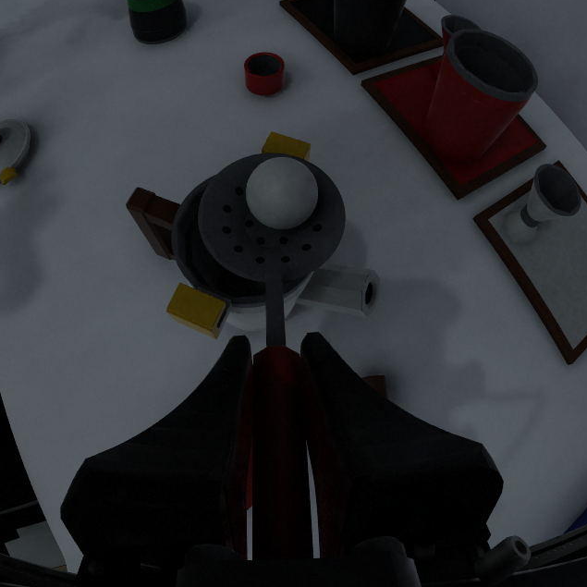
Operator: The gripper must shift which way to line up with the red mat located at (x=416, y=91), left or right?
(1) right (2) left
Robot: 1
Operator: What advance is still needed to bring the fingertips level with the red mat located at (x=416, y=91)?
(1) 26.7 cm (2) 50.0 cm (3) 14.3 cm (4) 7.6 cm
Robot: 1
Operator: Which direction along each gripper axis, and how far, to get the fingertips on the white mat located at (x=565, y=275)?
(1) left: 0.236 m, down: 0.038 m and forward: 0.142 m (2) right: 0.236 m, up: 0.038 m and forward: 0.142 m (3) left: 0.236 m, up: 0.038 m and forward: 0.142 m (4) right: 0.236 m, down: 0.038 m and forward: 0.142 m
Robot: 4
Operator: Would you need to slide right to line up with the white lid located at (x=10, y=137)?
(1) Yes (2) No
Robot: 2
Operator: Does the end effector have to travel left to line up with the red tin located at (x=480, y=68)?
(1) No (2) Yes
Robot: 1
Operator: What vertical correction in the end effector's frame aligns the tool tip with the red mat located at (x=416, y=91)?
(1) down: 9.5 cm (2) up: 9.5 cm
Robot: 2
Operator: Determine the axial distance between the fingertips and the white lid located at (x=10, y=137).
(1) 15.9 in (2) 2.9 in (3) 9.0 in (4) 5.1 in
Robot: 3
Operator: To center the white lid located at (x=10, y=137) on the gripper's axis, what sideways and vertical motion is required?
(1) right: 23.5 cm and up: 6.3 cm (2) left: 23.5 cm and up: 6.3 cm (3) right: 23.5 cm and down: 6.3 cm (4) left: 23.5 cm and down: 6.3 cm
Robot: 2
